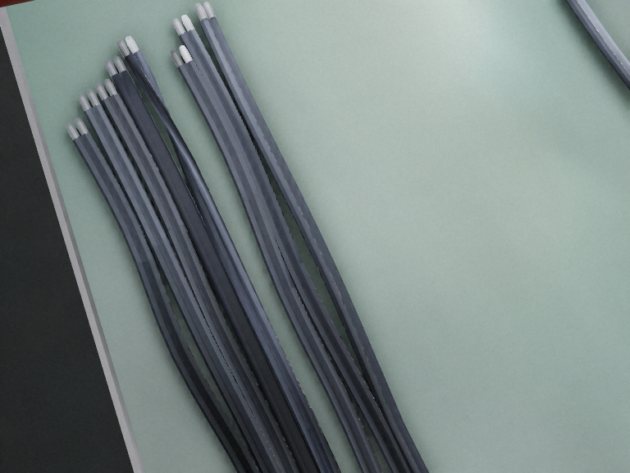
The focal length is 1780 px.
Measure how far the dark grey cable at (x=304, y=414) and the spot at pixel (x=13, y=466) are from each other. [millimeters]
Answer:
772
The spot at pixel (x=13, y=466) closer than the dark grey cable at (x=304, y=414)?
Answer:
No.
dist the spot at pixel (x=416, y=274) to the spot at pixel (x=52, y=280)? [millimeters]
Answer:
789
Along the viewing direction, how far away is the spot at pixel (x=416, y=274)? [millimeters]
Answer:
665
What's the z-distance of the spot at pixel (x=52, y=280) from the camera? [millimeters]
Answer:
1414
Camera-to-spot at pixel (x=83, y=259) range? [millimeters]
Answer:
648
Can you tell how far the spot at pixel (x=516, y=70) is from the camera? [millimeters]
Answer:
696
